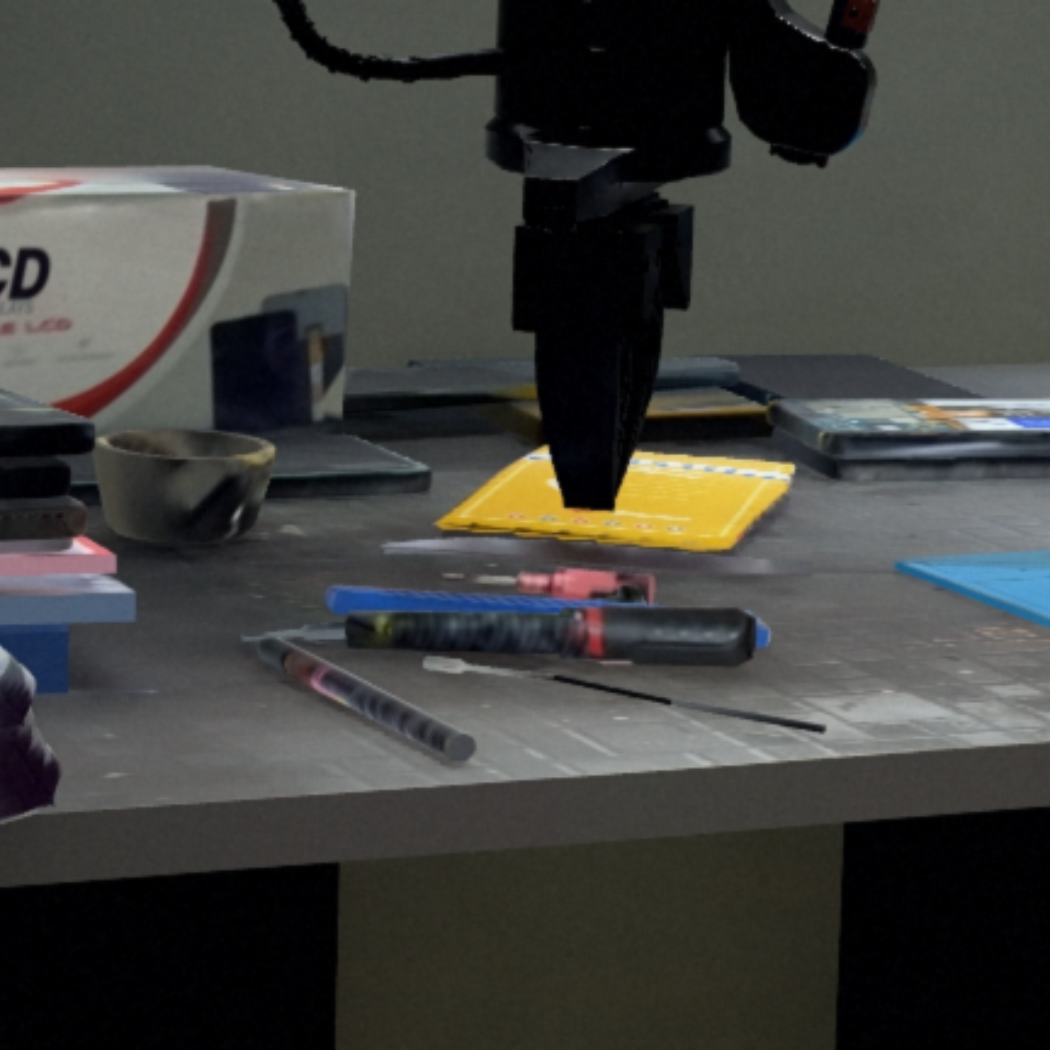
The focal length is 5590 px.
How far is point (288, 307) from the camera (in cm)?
191.1
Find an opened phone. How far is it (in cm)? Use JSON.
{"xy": [856, 424], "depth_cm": 194.0}
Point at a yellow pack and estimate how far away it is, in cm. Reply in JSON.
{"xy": [642, 504], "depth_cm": 181.4}
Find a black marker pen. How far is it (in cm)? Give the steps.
Location: (523, 630)
Edges: (345, 634), (595, 634)
Span in pixels = 595 − 345 = 250 px
Real span ≈ 7.3 cm
Depth = focal length × real span / span in pixels = 5590 × 7.3 / 250 = 163.2 cm
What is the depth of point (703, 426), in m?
1.99
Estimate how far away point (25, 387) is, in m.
1.88
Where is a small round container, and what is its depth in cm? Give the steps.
Location: (193, 465)
Edges: (97, 484), (266, 484)
Span in pixels = 266 − 97 = 169 px
Real span ≈ 5.3 cm
Depth = focal length × real span / span in pixels = 5590 × 5.3 / 169 = 175.3 cm
